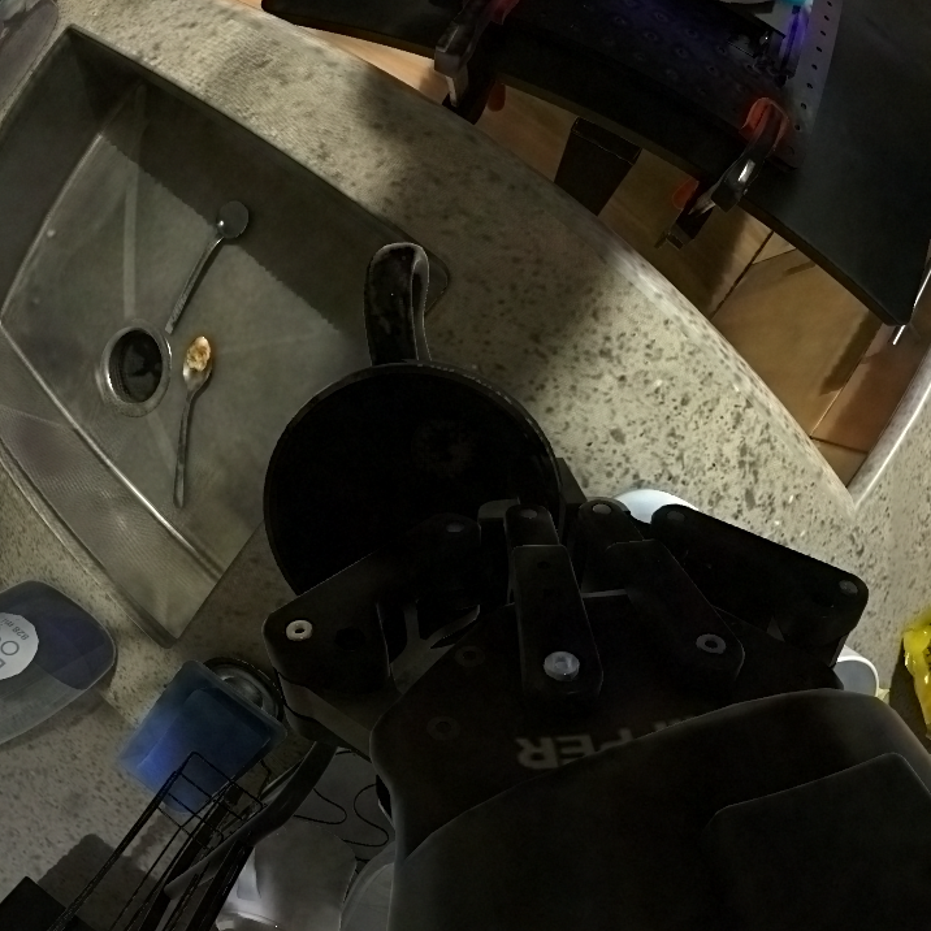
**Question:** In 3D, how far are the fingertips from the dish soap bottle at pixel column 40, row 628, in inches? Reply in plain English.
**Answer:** Straight-line range from the fingertips to the dish soap bottle at pixel column 40, row 628: 16.3 inches.

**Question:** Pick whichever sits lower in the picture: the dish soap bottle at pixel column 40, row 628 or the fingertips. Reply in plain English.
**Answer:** The dish soap bottle at pixel column 40, row 628 is lower in the picture.

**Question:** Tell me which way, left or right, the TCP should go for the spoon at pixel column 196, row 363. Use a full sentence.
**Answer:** The spoon at pixel column 196, row 363 is positioned to the gripper's left.

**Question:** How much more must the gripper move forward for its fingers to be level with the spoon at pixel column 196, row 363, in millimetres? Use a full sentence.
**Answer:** Looking down the gripper's axis, the fingertips are behind the spoon at pixel column 196, row 363 by 314 millimetres.

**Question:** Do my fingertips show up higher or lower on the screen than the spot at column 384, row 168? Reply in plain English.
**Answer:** In the image, the fingertips appear lower than the spot at column 384, row 168.

